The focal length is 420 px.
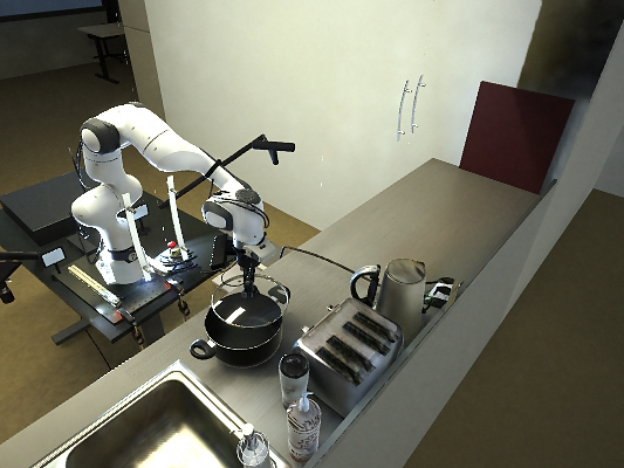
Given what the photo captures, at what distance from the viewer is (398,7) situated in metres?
2.316

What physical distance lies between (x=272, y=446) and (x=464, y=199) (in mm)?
1567

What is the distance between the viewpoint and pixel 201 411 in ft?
4.074

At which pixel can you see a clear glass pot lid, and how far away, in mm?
(275, 302), 1354 mm

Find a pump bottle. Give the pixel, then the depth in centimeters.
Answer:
(299, 422), 98.4 centimeters

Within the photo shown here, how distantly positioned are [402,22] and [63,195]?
199.6 centimetres

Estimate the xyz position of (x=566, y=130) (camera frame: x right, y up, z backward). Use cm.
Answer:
(121.2, 49.4, -204.8)

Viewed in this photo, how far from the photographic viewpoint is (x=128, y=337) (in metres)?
2.580

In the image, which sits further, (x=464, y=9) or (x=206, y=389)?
(x=464, y=9)

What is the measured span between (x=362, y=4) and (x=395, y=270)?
71.80 inches

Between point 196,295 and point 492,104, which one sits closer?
point 492,104

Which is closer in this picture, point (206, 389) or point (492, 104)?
point (206, 389)

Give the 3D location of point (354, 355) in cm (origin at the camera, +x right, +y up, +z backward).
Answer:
(11.4, -32.9, -115.2)

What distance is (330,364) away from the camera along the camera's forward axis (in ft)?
3.690

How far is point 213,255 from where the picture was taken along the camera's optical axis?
1.213m

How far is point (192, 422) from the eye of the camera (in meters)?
1.323

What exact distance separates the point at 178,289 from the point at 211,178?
55.4 centimetres

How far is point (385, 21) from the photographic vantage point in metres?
2.398

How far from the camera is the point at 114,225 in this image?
1449mm
